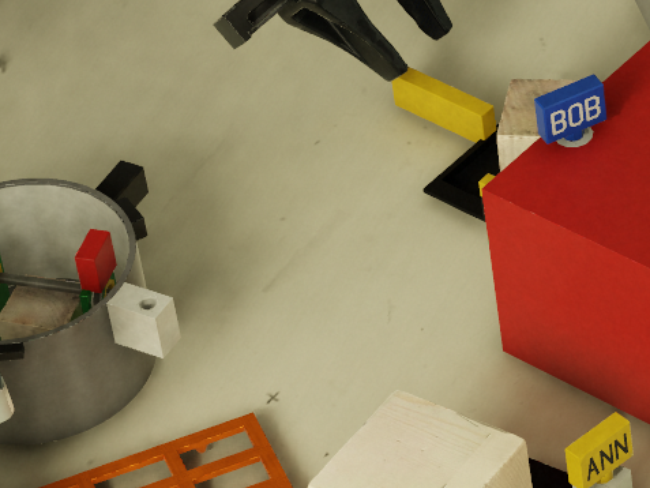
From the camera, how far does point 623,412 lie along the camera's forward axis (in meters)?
2.127

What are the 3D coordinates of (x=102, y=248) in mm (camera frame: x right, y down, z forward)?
(-118, 3, 2134)

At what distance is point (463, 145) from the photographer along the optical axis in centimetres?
230.2

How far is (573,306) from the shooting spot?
2.099 m

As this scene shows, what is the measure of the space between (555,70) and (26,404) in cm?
40.0

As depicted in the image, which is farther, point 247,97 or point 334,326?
point 247,97

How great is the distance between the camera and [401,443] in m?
2.007

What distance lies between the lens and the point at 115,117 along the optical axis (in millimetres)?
2359

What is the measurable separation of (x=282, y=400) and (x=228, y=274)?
0.109 meters

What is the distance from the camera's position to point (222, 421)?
2.159m

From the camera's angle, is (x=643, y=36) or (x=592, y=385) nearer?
(x=592, y=385)

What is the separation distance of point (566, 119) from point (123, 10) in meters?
0.423

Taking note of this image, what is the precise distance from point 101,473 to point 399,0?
0.355 meters

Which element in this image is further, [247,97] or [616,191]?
[247,97]

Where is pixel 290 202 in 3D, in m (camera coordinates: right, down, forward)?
(-0.019, -0.024, 2.284)

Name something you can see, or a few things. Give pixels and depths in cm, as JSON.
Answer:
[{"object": "blue tag", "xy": [573, 117], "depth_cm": 210.0}, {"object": "rod", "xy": [53, 282], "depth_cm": 217.6}, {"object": "large pale wooden cube", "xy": [458, 480], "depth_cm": 198.2}, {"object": "yellow tag", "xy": [587, 450], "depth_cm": 202.1}]

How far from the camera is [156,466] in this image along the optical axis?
7.022 ft

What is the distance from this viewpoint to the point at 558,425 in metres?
2.125
